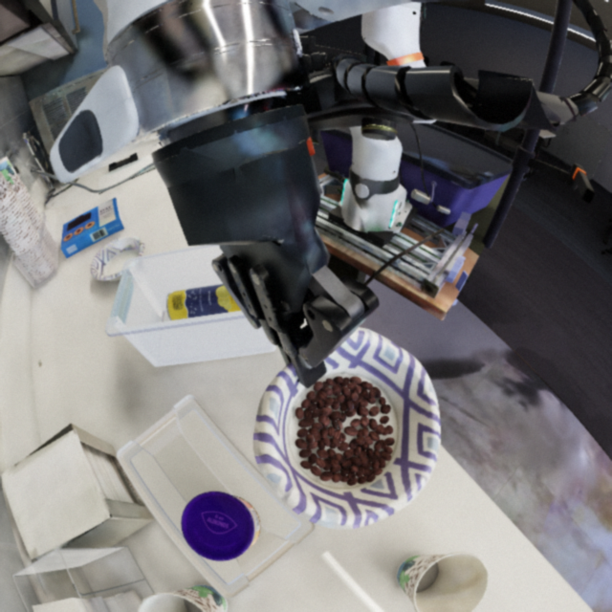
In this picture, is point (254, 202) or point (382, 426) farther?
point (382, 426)

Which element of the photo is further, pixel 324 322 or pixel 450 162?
pixel 450 162

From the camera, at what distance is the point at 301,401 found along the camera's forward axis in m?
0.231

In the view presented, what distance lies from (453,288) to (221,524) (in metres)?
0.686

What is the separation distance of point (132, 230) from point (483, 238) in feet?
3.352

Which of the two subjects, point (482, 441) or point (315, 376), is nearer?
point (315, 376)

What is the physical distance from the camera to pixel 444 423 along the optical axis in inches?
48.35

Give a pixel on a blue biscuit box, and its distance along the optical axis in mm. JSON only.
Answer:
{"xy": [101, 219], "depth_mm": 694}

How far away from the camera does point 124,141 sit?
91mm

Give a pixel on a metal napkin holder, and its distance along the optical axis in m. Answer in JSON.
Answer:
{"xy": [119, 530], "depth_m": 0.257}

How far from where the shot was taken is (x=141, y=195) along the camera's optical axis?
0.840 m

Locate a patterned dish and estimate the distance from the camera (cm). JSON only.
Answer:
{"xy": [313, 498], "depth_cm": 17.9}

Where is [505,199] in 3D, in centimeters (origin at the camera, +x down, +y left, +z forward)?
(-28.8, -53.9, 65.2)

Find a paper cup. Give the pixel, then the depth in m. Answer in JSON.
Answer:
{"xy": [443, 580], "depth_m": 0.242}

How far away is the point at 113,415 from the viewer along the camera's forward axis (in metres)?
0.407

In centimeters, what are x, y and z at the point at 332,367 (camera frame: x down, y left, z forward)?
(5.0, -2.1, 24.1)

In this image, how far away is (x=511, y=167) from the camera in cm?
72.8

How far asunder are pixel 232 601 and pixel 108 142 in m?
0.480

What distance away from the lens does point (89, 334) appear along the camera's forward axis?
50.5 cm

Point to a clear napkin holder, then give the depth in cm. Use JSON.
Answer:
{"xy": [126, 581], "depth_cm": 21.2}

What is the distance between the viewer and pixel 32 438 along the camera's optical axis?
1.087 ft

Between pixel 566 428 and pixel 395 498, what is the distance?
175.9 centimetres
